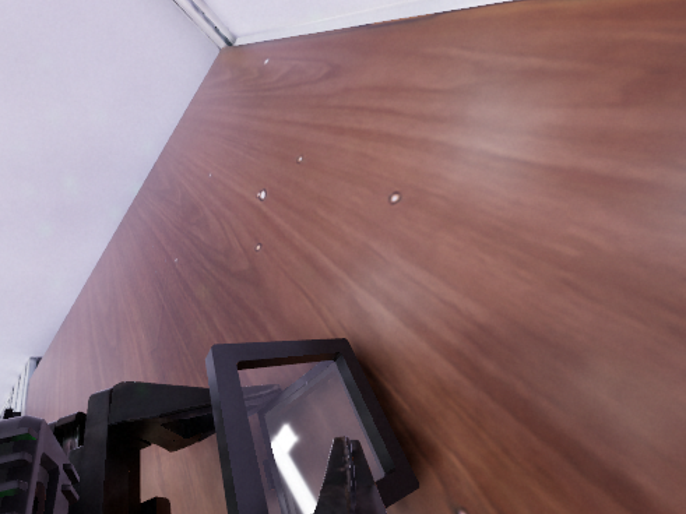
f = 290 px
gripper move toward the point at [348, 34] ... right 1.1 cm, up 19.7 cm, forward 26.6 cm
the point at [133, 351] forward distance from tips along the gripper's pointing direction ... 20.4 cm
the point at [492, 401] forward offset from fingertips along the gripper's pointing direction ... 2.6 cm
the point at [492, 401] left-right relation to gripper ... right
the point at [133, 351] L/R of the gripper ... left
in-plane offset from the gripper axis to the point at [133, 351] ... left 22.4 cm, down 10.8 cm
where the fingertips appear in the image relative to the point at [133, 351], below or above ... below
